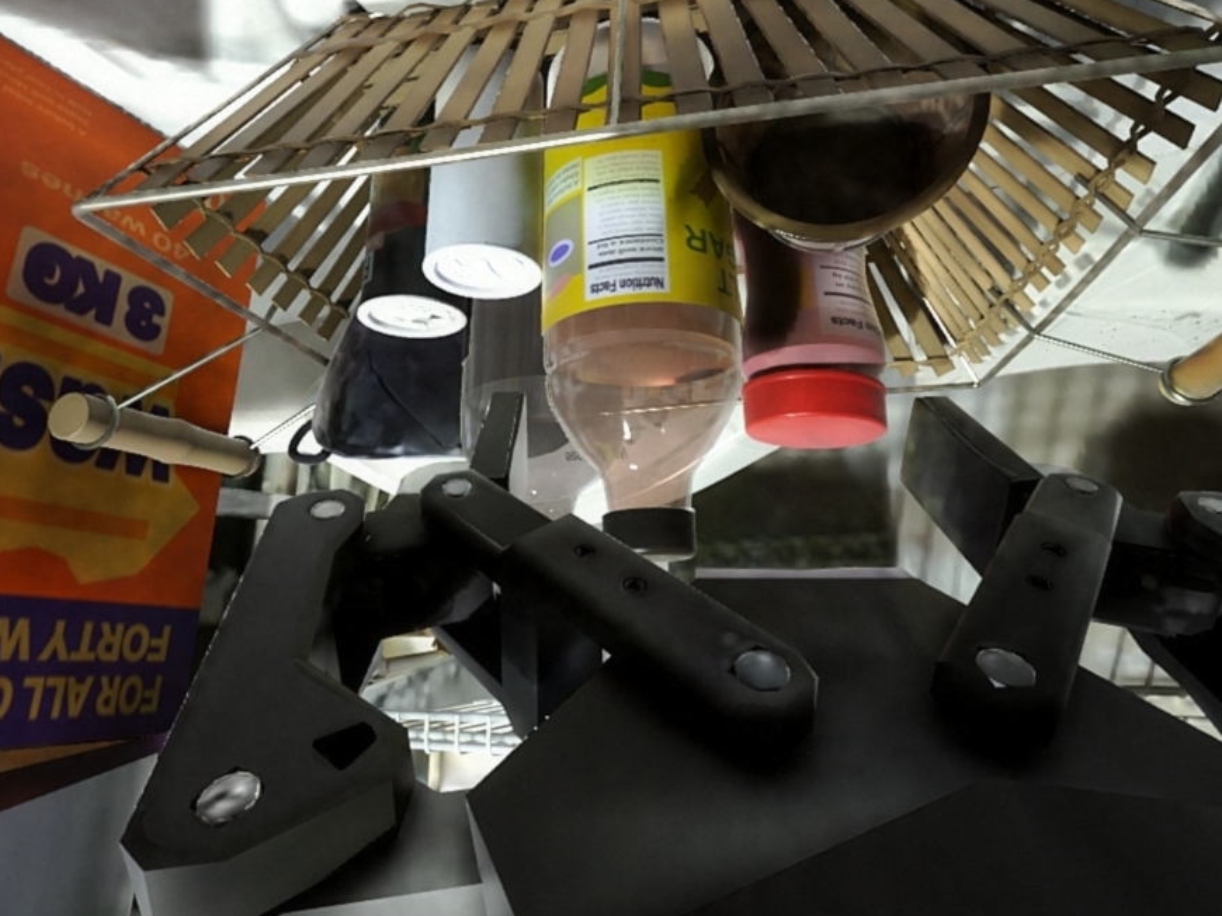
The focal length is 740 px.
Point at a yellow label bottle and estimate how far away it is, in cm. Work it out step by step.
Pixel: (634, 239)
Edge pixels: (542, 327), (741, 318)
Size in pixels = √((741 − 542)² + (327 − 318)²) = 199 px
Actual size ≈ 6.4 cm
Depth = focal length × actual size ÷ size in pixels = 740 × 6.4 ÷ 199 = 23.8 cm
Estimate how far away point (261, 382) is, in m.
0.597
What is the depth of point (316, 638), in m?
0.086
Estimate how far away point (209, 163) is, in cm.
22.5
